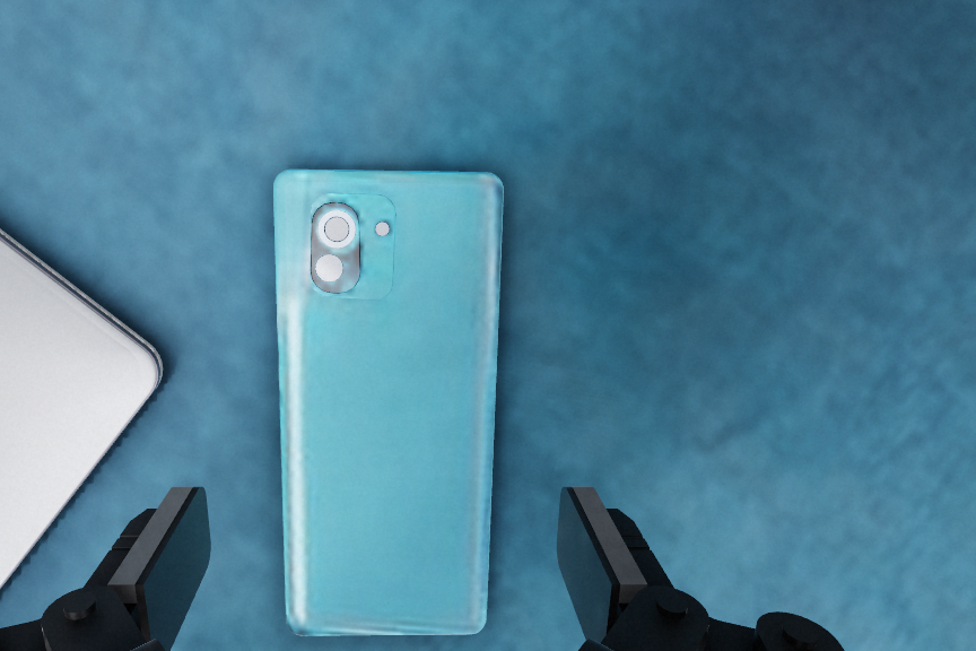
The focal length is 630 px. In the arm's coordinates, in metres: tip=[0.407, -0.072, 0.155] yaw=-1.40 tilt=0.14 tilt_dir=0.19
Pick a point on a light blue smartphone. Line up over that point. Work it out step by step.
Light blue smartphone: pixel (383, 244)
Spot straight below the gripper: (389, 434)
Gap right in the picture ~ -0.001 m
Gap up in the picture ~ 0.065 m
Picture right, in the arm's axes = (cos(yaw), sin(yaw)) = (cos(-1.40), sin(-1.40)) = (0.170, -0.985)
Picture up, in the arm's axes = (-sin(yaw), cos(yaw)) = (0.985, 0.170)
Move = gap right * picture right + gap up * picture up = -0.001 * (0.170, -0.985) + 0.065 * (0.985, 0.170) = (0.064, 0.012) m
New position = tip + move = (0.407, -0.072) + (0.064, 0.012) = (0.471, -0.060) m
Distance to move = sqrt(0.064**2 + 0.012**2) = 0.065 m
Already lined up (within 0.02 m)? 0.065 >= 0.02, so no
